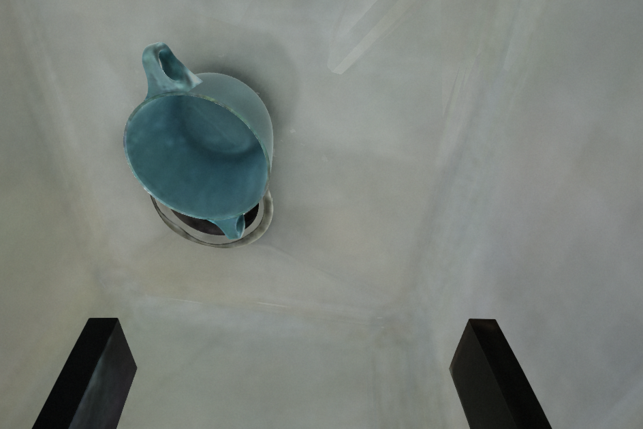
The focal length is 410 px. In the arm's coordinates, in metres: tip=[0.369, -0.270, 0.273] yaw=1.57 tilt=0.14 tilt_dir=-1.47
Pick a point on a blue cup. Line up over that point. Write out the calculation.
Blue cup: at (229, 134)
Spot straight below the gripper: (335, 65)
Error right in the picture ≈ -0.080 m
Error up in the picture ≈ -0.056 m
Picture right, in the arm's axes = (cos(yaw), sin(yaw)) = (cos(1.57), sin(1.57)) = (0.001, 1.000)
Picture up, in the arm's axes = (-sin(yaw), cos(yaw)) = (-1.000, 0.001)
Move = error right × picture right + error up × picture up = -0.080 × (0.001, 1.000) + (-0.056) × (-1.000, 0.001) = (0.056, -0.080) m
Target = tip + move = (0.369, -0.270) + (0.056, -0.080) = (0.425, -0.350) m
Distance to move = √(0.056² + (-0.080)²) = 0.098 m
Lined up before moving (within 0.02 m)? 0.098 ≥ 0.02, so no
